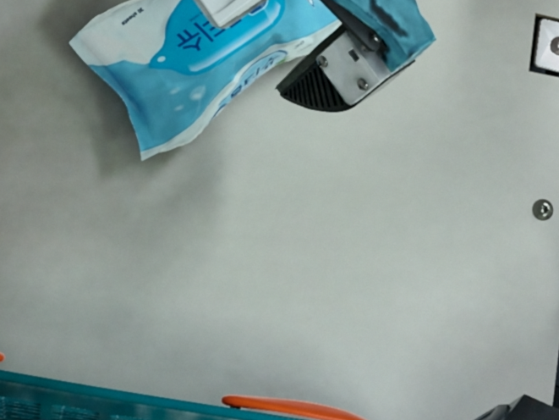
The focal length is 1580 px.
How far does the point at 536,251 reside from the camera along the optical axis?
0.96 metres

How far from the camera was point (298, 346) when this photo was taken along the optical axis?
93.4 centimetres

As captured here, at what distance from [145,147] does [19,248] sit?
9.6cm

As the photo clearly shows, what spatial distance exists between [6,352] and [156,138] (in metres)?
0.15

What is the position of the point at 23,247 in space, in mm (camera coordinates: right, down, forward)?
(-148, 22, 920)

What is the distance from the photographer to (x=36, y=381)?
847 millimetres

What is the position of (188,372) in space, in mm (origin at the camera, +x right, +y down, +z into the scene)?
(-53, 94, 923)

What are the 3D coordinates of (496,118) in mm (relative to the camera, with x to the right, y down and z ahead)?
(133, -56, 969)

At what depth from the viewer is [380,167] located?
955 mm

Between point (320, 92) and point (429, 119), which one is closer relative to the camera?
point (320, 92)

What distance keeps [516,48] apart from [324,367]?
23.1 cm

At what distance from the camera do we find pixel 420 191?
95.6cm

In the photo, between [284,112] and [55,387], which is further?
[284,112]

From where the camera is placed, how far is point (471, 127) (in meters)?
0.97

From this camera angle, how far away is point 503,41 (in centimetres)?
97.6

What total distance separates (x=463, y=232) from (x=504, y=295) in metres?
0.05

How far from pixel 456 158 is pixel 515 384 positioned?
141 millimetres

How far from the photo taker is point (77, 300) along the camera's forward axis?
3.018 ft

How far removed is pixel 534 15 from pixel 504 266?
0.16 m

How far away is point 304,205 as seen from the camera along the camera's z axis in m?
0.95
